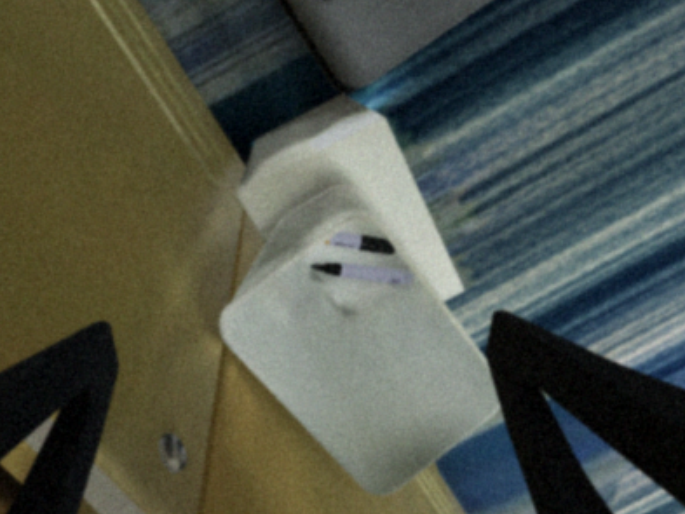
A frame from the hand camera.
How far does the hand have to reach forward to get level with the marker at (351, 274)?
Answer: Around 37.4 cm
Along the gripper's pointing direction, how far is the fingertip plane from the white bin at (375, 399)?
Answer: Around 26.8 cm
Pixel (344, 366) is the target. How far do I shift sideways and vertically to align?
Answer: 4.0 cm to the right, 28.7 cm down
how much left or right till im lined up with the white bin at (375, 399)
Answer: 7.1 cm to the right
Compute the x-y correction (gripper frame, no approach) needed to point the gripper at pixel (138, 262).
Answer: 10.9 cm to the left, 9.2 cm down
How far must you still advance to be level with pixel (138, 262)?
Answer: Around 18.7 cm
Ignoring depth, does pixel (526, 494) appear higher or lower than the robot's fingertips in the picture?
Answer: Lower
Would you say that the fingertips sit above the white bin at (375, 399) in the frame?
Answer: Yes
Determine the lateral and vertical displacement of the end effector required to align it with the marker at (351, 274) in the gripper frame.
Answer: 5.4 cm to the right, 22.9 cm down
